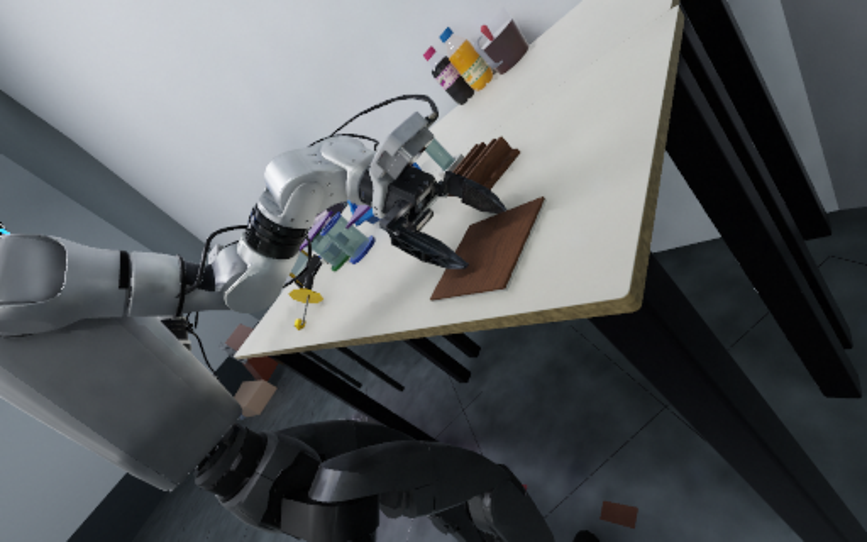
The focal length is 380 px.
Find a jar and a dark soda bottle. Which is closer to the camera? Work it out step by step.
Jar: pixel (337, 227), depth ≈ 71.1 cm
Dark soda bottle: pixel (441, 61), depth ≈ 93.9 cm
Compare the depths: 71.1 < 93.9
Closer to the camera: jar
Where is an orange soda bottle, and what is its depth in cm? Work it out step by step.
Location: (466, 53)
Endpoints: (448, 38), (485, 83)
Apparent span = √((485 - 448)² + (83 - 38)²) = 58 px
True span ≈ 13.2 cm
Distance = focal length · true span / apparent span = 380 · 13.2 / 58 = 86.5 cm
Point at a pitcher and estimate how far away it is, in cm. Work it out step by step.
Location: (502, 39)
Endpoints: (484, 60), (517, 26)
Apparent span = √((517 - 484)² + (60 - 26)²) = 47 px
True span ≈ 10.1 cm
Distance = focal length · true span / apparent span = 380 · 10.1 / 47 = 81.7 cm
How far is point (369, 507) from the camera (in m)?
0.483
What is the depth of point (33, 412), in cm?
36.8
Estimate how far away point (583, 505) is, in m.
0.891
